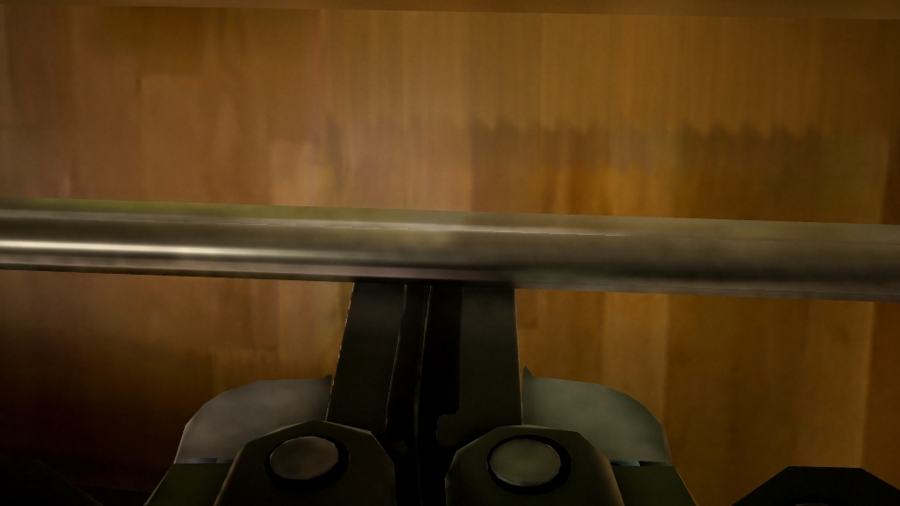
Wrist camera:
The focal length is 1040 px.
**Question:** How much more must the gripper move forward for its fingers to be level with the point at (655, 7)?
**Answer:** Around 2.2 in

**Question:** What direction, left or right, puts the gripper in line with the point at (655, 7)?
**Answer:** Right

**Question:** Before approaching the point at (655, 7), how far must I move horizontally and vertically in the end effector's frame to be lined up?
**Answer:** Right: 1.3 in / up: 0.7 in

